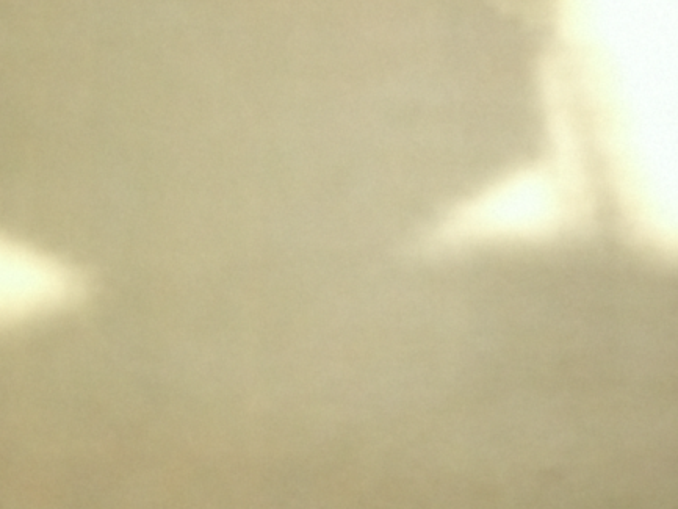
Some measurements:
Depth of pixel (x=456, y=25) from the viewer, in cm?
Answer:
The camera is 24.3 cm from pixel (x=456, y=25).
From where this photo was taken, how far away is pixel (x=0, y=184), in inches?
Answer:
Approximately 9.7 in.
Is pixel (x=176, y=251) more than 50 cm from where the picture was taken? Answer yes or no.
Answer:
no
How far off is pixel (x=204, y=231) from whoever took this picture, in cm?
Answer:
Estimated at 24.9 cm.
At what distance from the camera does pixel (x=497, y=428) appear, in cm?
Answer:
25.4 cm from the camera.
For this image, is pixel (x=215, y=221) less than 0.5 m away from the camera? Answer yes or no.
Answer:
yes
